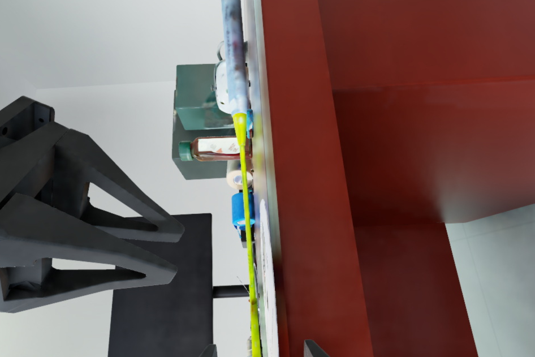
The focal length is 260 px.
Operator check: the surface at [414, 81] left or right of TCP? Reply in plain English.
It's right for the surface at [414, 81].
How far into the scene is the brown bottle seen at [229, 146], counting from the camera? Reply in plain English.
46.7 cm or so.
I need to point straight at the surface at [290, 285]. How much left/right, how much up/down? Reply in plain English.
You'd go 1.7 cm to the right and 0.6 cm up.
